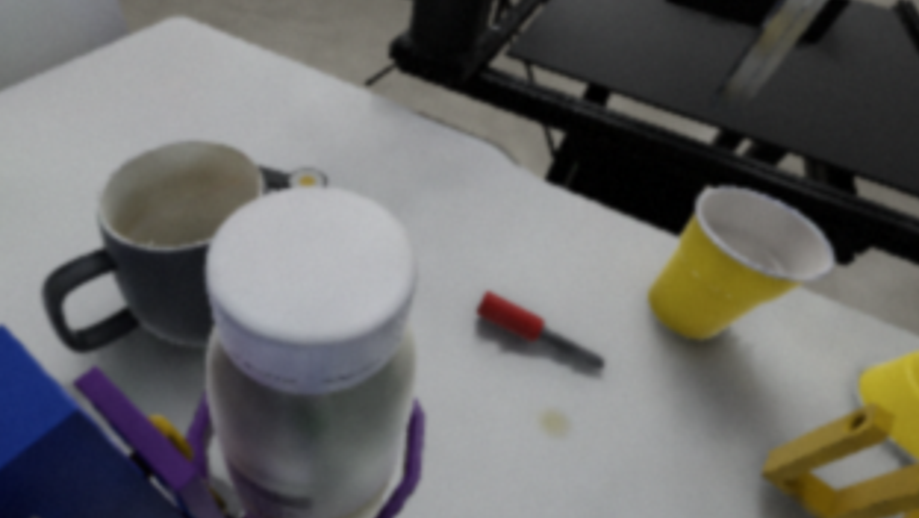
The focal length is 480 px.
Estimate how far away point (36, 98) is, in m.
0.412
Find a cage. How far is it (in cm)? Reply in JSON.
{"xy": [198, 498], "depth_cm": 7.5}
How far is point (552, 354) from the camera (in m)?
0.300
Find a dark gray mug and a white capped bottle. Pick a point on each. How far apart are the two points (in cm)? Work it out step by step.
Dark gray mug: pixel (166, 260), depth ~ 21.4 cm
White capped bottle: pixel (272, 263), depth ~ 8.6 cm
Difference across the image ~ 8.0 cm
Depth difference = 21.4 - 8.6 = 12.8 cm
Total distance = sqrt(difference across the image**2 + depth difference**2) = sqrt(8.0**2 + 12.8**2) = 15.1 cm
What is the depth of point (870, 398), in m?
0.294
